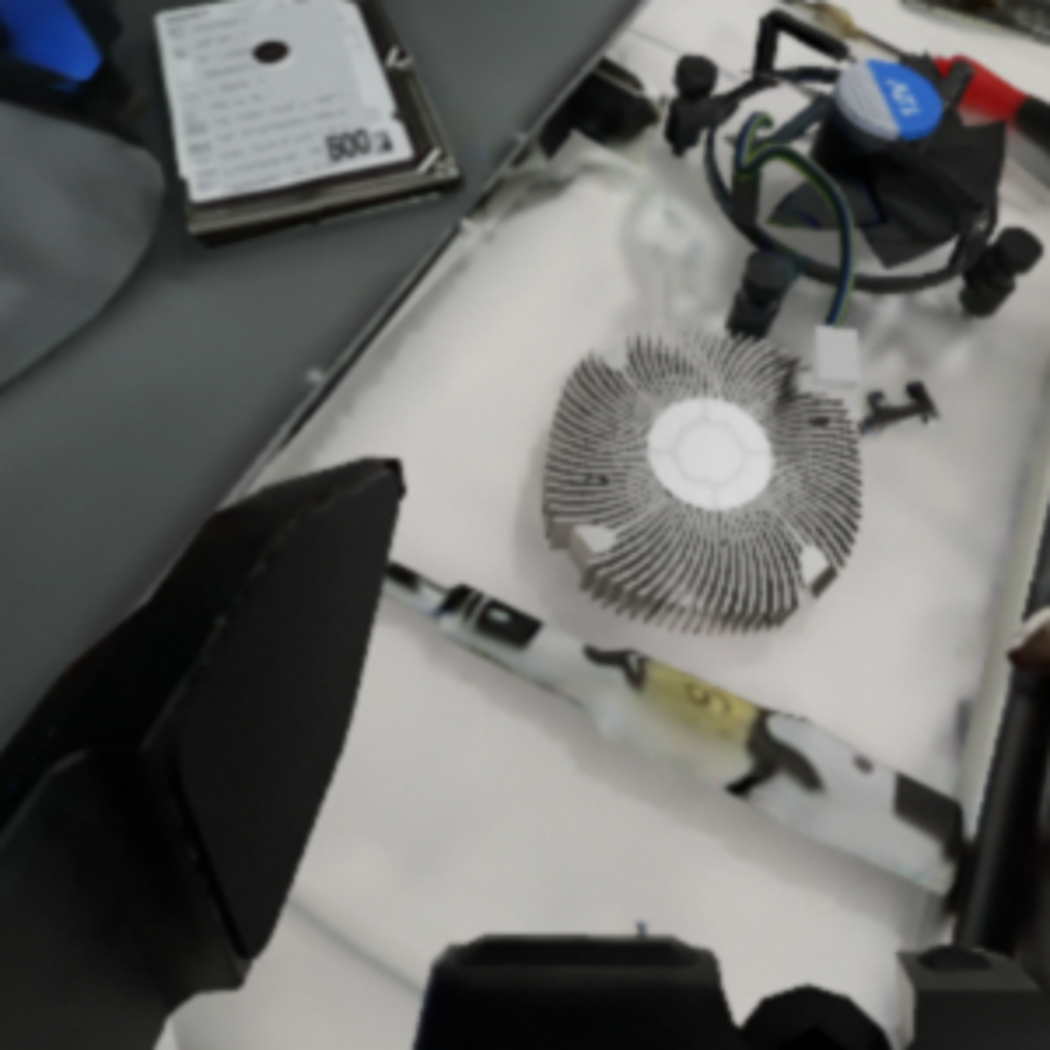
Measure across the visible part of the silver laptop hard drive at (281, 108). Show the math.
Physical span ≈ 6.6 cm
Opposite edges: (175, 132), (419, 77)
Span in the image = √((419 - 175)² + (132 - 77)²) = 250 px
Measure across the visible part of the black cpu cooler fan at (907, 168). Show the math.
Physical span ≈ 9.1 cm
Opposite edges: (735, 224), (1004, 138)
Span in the image = √((1004 - 735)² + (224 - 138)²) = 282 px
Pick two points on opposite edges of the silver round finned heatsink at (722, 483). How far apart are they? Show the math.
Physical span ≈ 8.4 cm
Opposite edges: (546, 458), (864, 503)
Span in the image = √((864 - 546)² + (503 - 458)²) = 321 px
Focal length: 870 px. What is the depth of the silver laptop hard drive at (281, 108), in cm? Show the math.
Depth = focal length × physical span / span in the image = 870 × 6.6 / 250 = 23.0 cm
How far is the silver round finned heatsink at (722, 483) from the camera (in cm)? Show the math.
Depth = focal length × physical span / span in the image = 870 × 8.4 / 321 = 22.8 cm
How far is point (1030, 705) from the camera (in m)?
0.212
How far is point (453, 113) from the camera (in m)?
0.255
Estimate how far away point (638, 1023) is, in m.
0.026
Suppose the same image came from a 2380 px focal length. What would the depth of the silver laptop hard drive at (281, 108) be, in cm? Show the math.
Depth = focal length × physical span / span in the image = 2380 × 6.6 / 250 = 62.8 cm
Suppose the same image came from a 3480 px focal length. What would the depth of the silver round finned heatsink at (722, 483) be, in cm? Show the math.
Depth = focal length × physical span / span in the image = 3480 × 8.4 / 321 = 91.1 cm
